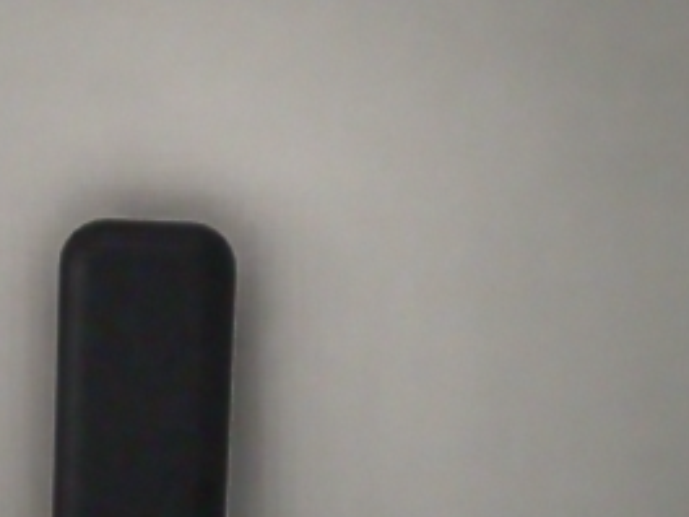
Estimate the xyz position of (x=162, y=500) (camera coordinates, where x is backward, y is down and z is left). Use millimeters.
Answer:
(-142, 17, 13)

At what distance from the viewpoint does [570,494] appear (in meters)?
0.155

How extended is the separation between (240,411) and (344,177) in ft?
0.063

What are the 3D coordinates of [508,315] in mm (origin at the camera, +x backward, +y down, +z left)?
(-152, 4, -12)

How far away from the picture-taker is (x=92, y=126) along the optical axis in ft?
0.484

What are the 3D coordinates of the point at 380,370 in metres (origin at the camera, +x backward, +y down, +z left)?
(-0.152, 0.008, -0.003)

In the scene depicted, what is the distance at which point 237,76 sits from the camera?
0.486ft

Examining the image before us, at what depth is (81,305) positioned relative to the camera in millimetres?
141

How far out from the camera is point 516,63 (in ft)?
0.493

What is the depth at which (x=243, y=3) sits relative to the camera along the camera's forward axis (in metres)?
0.148

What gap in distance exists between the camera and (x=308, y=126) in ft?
0.489

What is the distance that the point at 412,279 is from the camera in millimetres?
151

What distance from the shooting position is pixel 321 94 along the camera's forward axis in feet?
0.489
